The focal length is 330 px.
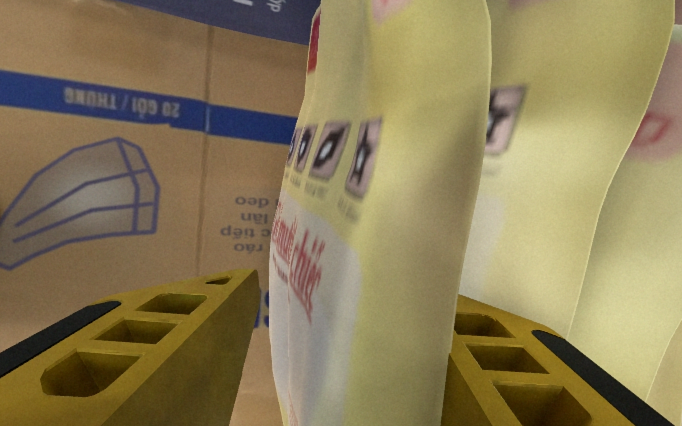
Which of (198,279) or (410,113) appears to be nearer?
(410,113)

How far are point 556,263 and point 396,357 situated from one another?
4.2 centimetres

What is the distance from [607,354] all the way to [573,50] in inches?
2.82

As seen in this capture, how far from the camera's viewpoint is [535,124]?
0.079 meters

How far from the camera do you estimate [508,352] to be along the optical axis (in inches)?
2.43

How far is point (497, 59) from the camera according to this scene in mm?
89

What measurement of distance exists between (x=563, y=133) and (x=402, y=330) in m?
0.057

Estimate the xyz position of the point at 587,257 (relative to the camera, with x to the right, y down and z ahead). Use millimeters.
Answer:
(52, 10, 70)

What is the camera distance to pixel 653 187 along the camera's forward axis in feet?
0.252

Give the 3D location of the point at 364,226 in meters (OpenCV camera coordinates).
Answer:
(0.005, 0.003, 0.068)

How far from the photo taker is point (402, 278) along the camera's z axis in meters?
0.061

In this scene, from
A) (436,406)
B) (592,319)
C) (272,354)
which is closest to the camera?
(436,406)

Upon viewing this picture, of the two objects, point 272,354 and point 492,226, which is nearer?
point 492,226

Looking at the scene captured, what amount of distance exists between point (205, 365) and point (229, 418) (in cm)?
2.7

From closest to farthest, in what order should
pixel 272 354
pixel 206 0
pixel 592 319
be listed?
pixel 592 319 → pixel 272 354 → pixel 206 0

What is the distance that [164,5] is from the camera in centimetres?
16.8

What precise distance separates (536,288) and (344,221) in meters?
0.047

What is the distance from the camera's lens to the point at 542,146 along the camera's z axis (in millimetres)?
78

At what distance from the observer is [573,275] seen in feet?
0.235

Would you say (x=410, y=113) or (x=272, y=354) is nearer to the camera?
(x=410, y=113)

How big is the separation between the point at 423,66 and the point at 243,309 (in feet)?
0.232

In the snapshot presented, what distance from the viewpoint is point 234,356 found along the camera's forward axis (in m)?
0.082

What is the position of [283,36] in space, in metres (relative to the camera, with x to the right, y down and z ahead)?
(-0.032, -0.098, 0.187)
